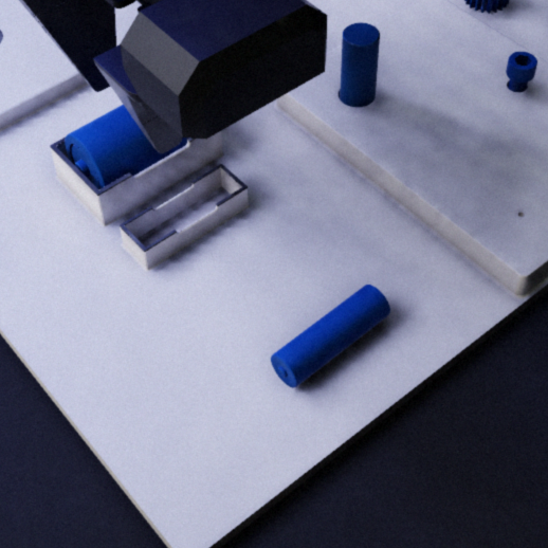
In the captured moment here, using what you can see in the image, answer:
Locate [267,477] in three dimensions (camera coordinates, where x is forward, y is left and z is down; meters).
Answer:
(0.380, 0.003, 0.071)

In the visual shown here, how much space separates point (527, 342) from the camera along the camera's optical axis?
42.2cm

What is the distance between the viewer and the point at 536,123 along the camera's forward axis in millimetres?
467

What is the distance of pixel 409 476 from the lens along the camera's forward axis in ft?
1.272

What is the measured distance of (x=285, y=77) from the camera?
13.59 inches

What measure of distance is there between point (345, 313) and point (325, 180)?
0.084 metres

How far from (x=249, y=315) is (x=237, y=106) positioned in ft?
0.361

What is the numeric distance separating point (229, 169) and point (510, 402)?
0.518 ft

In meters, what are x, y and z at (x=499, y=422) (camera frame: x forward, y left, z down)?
(0.401, -0.083, 0.054)

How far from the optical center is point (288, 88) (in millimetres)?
350

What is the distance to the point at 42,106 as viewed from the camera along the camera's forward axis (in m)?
0.498

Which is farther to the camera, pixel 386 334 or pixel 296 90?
pixel 296 90

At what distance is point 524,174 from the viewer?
1.473 feet

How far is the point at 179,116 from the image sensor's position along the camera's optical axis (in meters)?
0.333

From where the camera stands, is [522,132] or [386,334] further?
[522,132]

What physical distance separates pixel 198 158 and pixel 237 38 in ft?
0.468

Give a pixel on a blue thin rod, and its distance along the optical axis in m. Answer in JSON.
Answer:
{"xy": [373, 306], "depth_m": 0.408}
